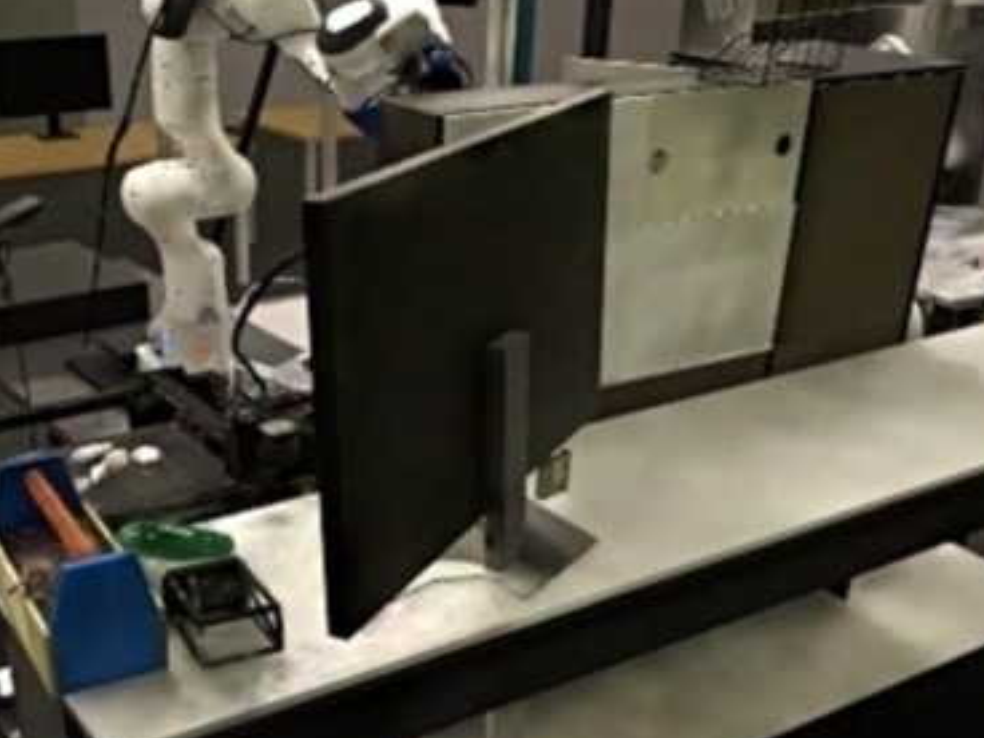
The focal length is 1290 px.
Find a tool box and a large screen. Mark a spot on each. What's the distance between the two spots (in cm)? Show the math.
Tool box: pixel (78, 613), depth ≈ 114.2 cm
Large screen: pixel (453, 314), depth ≈ 118.3 cm
Gap in the image plane ≈ 43.0 cm
Depth gap = 118.3 - 114.2 = 4.1 cm
Straight-line distance = √(gap in the image plane² + depth gap²) = √(43.0² + 4.1²) = 43.2 cm
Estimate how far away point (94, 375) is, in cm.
257.7
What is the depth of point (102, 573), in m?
1.136
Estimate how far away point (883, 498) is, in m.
1.541
